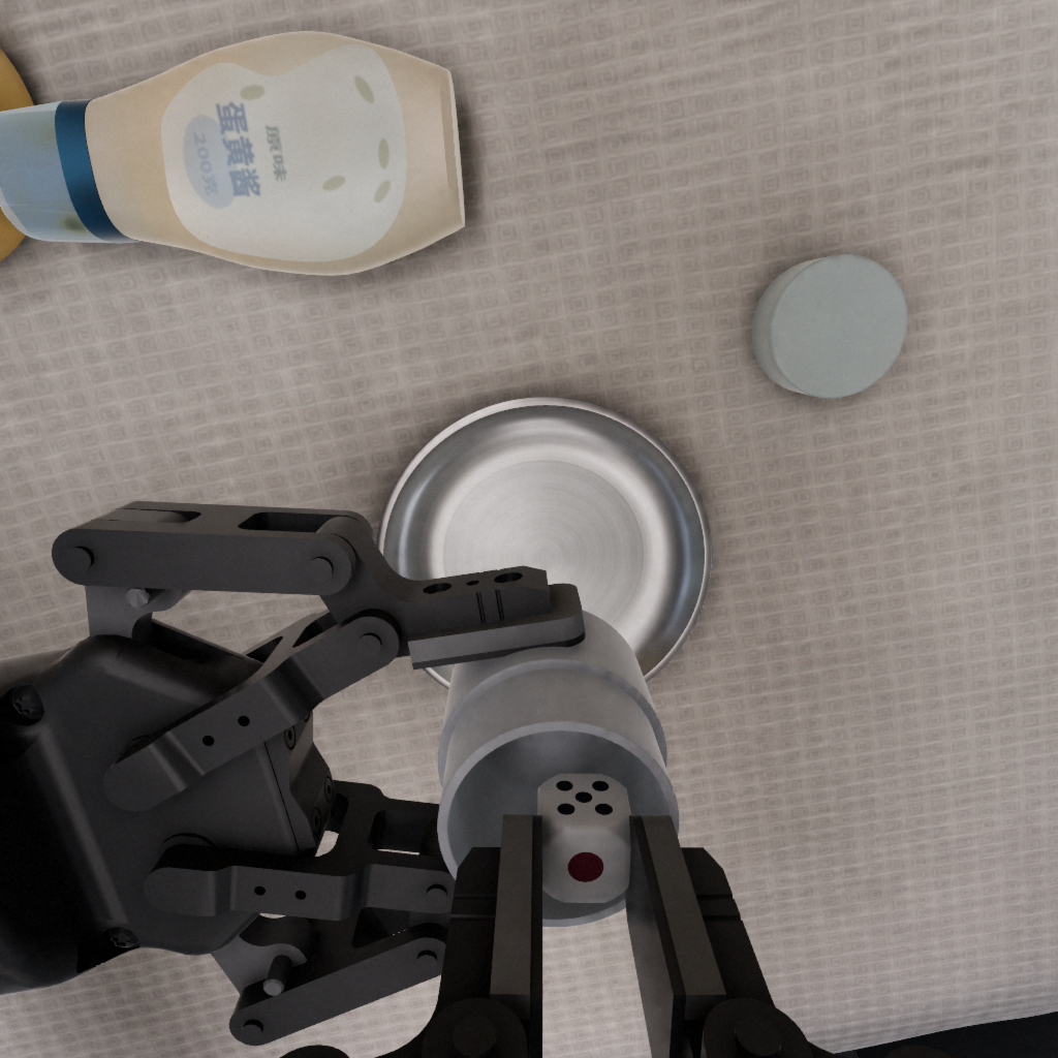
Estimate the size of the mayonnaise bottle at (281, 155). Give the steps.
True size ≈ 12.5 cm
Opposite edges: (63, 174), (458, 141)
Apparent size = √((458 - 63)² + (174 - 141)²) = 396 px
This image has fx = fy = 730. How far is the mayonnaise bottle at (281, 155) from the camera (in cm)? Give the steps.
Distance = focal length · true size / apparent size = 730 · 12.5 / 396 = 23.0 cm
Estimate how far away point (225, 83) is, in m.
0.223
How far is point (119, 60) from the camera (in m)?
0.259
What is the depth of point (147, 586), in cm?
14.7
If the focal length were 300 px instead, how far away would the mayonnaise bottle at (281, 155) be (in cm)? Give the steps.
Distance = focal length · true size / apparent size = 300 · 12.5 / 396 = 9.5 cm
